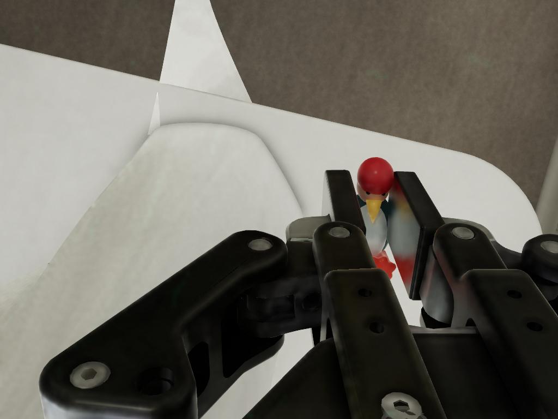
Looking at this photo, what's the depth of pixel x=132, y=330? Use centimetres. 9.6
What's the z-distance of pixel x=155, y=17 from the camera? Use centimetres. 105.3
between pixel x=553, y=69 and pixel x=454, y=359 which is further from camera pixel x=553, y=69
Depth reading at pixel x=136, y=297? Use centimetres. 22.2
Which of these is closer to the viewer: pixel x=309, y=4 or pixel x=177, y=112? pixel x=177, y=112
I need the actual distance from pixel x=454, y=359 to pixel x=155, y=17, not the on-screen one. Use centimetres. 106.1
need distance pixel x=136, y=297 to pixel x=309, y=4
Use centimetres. 94.8
